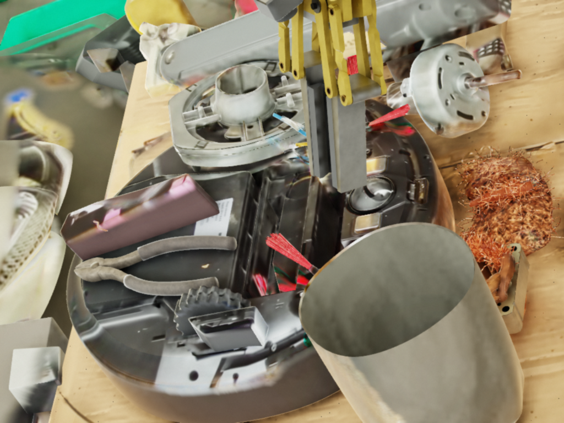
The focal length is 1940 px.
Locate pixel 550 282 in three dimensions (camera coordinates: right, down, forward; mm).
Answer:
(215, 57, 1554)

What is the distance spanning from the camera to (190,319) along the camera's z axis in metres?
1.55

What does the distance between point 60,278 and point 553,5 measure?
80.7 centimetres

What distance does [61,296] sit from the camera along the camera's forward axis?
7.669 ft

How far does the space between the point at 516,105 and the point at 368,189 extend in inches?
7.93

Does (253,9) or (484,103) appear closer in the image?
(484,103)

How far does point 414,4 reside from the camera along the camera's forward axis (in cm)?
166.3

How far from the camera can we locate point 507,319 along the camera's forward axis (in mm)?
1499

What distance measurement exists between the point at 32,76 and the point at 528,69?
3.543ft

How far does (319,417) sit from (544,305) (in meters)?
0.20

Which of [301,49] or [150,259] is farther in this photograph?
[150,259]

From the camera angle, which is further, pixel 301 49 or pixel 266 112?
pixel 266 112

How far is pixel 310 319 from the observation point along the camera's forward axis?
56.07 inches

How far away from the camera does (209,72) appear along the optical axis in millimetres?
1770

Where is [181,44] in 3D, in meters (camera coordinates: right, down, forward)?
(-0.094, -0.155, 1.812)

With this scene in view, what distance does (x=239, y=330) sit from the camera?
1525 millimetres

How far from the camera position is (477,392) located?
4.593ft
